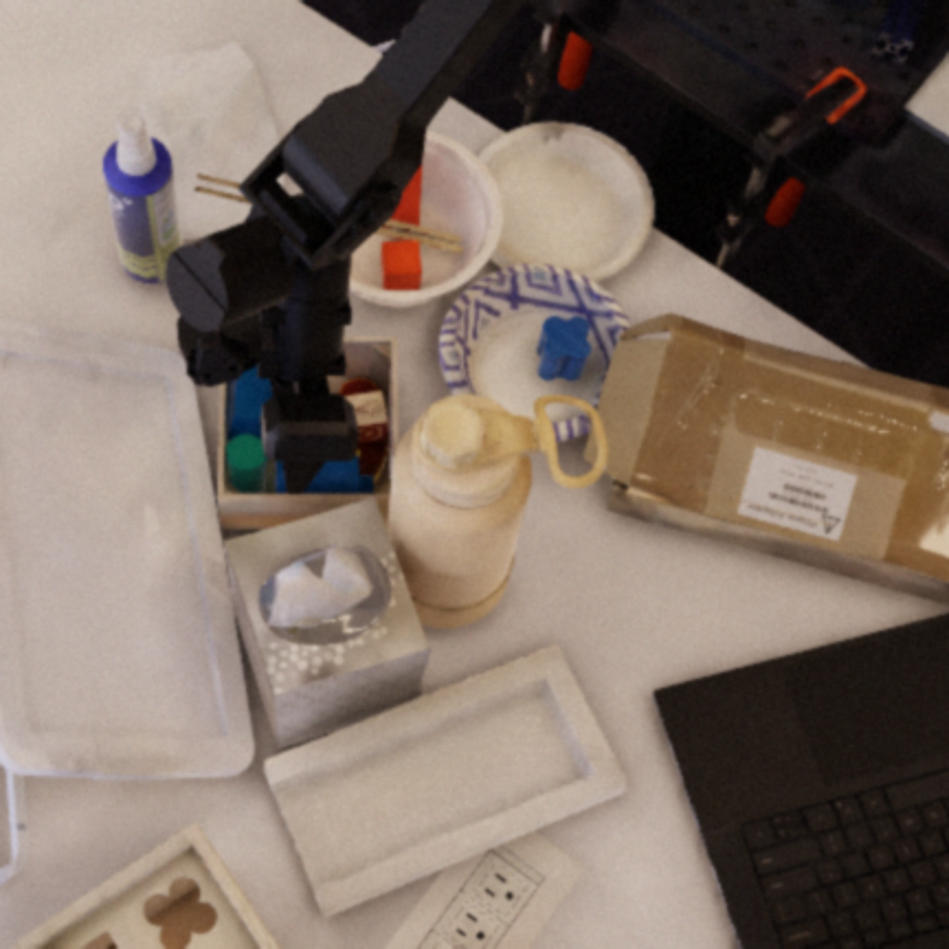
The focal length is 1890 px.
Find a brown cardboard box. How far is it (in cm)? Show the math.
Position in the image: (851, 477)
Opposite edges: (784, 559), (839, 362)
Apparent size = √((839 − 784)² + (559 − 362)²) = 205 px
Real size ≈ 15.0 cm
Distance from the camera = focal length × real size / apparent size = 1890 × 15.0 / 205 = 138.3 cm
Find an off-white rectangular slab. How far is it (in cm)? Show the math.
Position in the image: (462, 776)
Opposite edges: (292, 839), (593, 714)
Apparent size = √((593 − 292)² + (839 − 714)²) = 326 px
Real size ≈ 22.7 cm
Distance from the camera = focal length × real size / apparent size = 1890 × 22.7 / 326 = 131.6 cm
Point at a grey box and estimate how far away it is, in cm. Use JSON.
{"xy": [352, 618], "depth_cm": 123.8}
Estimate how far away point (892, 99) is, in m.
1.381
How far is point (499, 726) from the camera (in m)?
1.340
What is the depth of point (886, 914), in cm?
129.1
